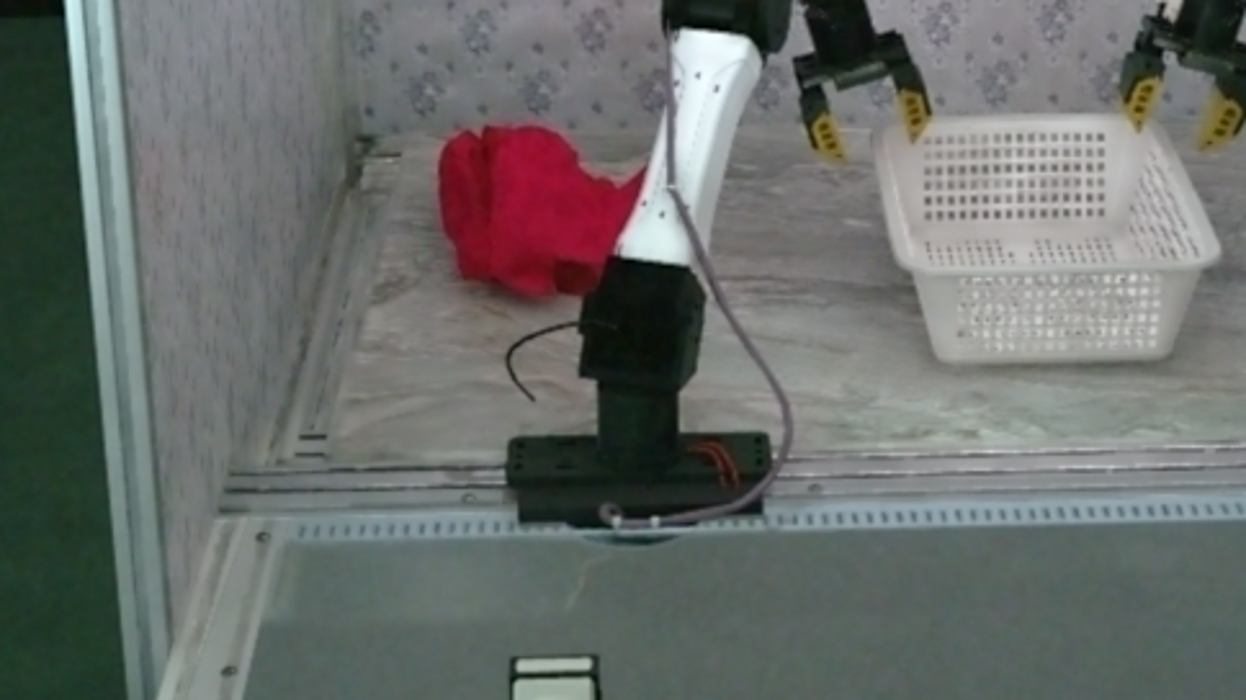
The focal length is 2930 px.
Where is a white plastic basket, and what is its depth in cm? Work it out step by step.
Position in the image: (1157, 312)
Edges: (891, 242), (1214, 232)
Size in the image = √((1214 − 891)² + (242 − 232)²) = 323 px
Real size ≈ 26.6 cm
Distance = focal length × real size / size in the image = 2930 × 26.6 / 323 = 241.3 cm
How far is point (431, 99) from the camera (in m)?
2.950
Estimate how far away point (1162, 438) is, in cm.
228.1
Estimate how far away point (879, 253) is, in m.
2.632
